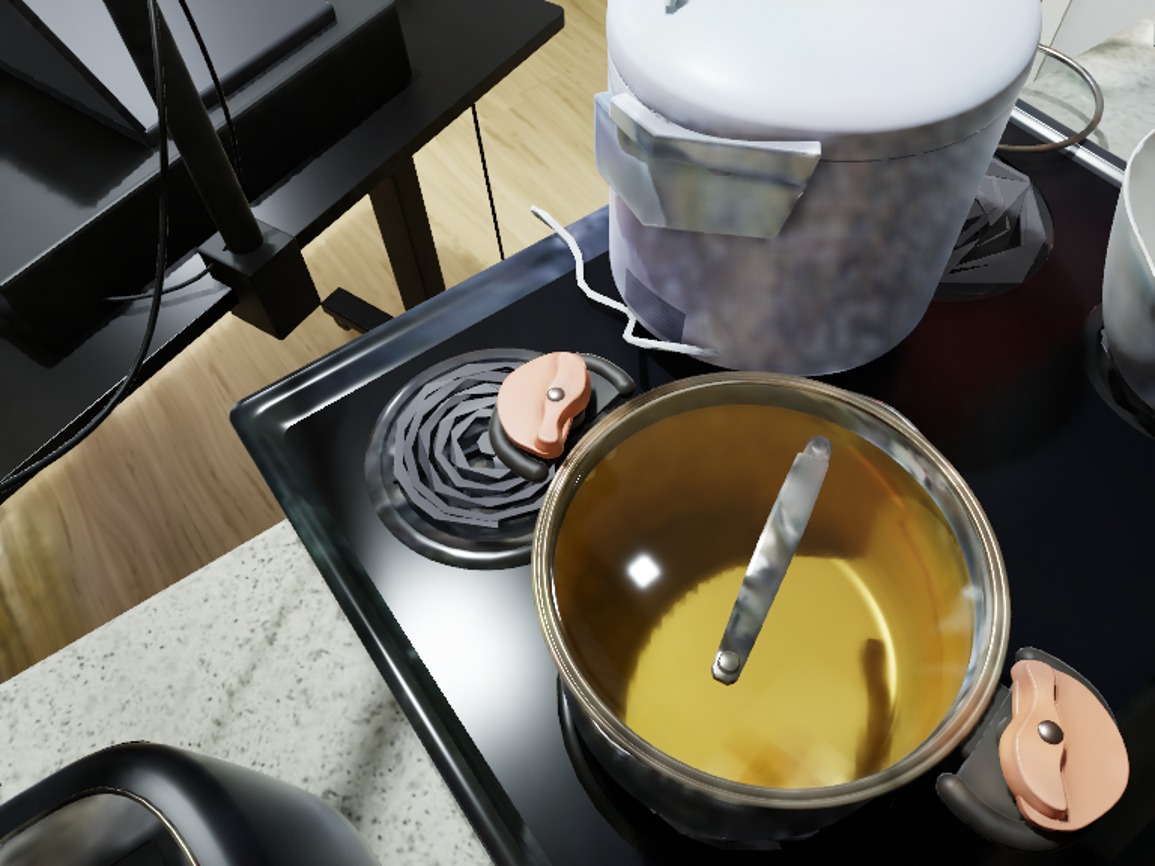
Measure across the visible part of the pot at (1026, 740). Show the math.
Actual size ≈ 8.0 cm
Opposite edges: (988, 838), (1094, 688)
Size in the image = sqrt((1094 - 988)^2 + (838 - 688)^2) = 184 px
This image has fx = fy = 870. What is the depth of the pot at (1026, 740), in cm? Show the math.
Depth = focal length * actual size / size in the image = 870 * 8.0 / 184 = 37.8 cm
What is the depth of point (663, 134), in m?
0.482
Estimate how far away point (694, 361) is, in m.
0.673
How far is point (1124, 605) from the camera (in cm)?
55.2
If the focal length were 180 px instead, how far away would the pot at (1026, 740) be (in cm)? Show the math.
Depth = focal length * actual size / size in the image = 180 * 8.0 / 184 = 7.8 cm
